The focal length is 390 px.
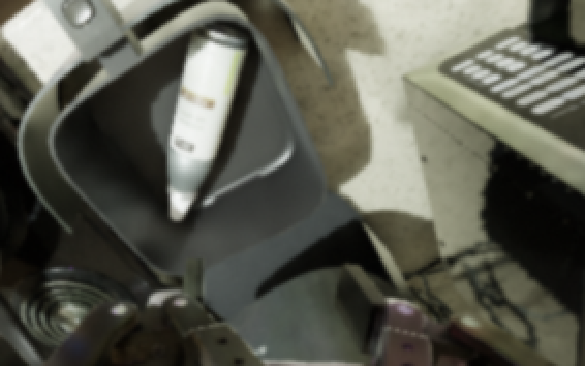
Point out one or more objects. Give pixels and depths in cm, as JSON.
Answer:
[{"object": "white can", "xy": [226, 50], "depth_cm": 37.3}]

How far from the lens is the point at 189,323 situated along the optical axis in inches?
4.01

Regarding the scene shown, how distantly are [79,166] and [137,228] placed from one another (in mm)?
87

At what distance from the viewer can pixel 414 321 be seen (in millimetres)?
123

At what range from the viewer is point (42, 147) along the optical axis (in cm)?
34.4

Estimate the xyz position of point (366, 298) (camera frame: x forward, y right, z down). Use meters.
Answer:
(0.141, 0.024, 0.044)

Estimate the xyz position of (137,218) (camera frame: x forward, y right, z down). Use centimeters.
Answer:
(40.4, -17.8, 4.2)

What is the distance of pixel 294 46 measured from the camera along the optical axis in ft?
1.473

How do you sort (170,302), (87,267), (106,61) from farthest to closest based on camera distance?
1. (87,267)
2. (106,61)
3. (170,302)

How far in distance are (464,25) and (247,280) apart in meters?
0.393

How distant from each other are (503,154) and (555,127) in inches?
1.26

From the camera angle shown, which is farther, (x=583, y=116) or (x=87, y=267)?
(x=87, y=267)

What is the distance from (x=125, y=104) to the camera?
0.422 m

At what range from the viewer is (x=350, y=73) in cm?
47.7

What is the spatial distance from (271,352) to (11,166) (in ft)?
1.092

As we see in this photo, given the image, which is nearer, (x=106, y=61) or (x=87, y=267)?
(x=106, y=61)

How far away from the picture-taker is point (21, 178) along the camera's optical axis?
15.12 inches

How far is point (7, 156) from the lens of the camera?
37.0 cm
